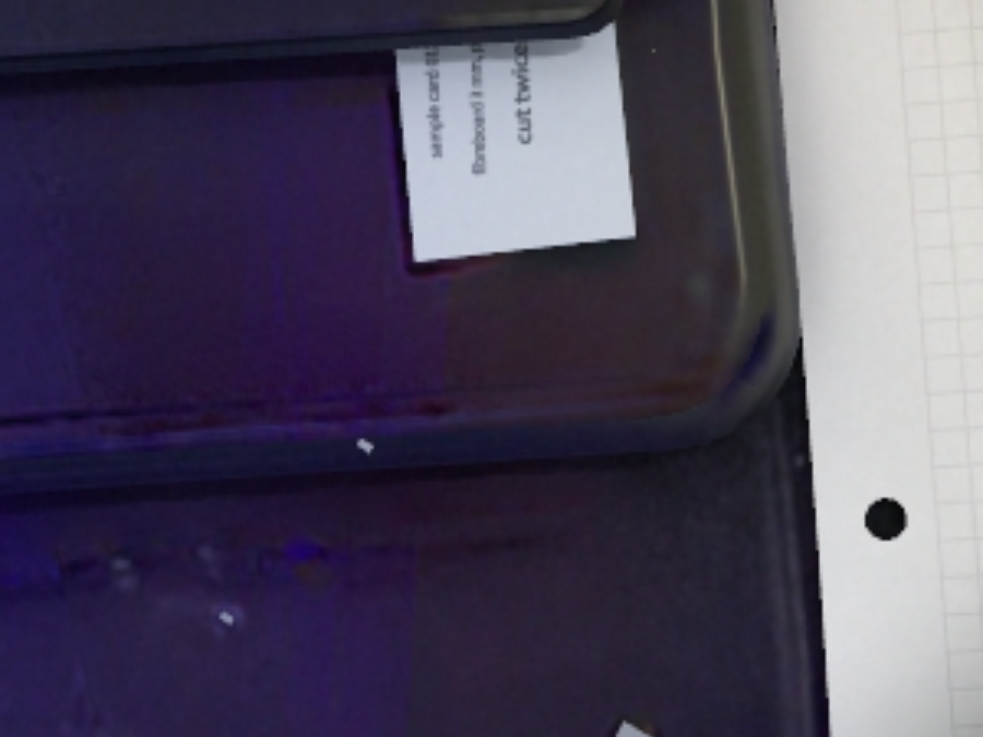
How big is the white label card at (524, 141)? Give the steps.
True span ≈ 3.0 cm
Edges: (406, 154), (625, 130)
Span in the image = √((625 - 406)² + (154 - 130)²) = 220 px
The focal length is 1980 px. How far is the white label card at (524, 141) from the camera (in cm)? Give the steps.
Distance = focal length · true span / span in the image = 1980 · 3.0 / 220 = 27.0 cm
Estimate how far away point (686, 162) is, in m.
0.268
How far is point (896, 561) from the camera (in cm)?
27.6
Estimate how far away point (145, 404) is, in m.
0.272
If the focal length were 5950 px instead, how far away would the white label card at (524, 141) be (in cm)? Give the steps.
Distance = focal length · true span / span in the image = 5950 · 3.0 / 220 = 81.1 cm
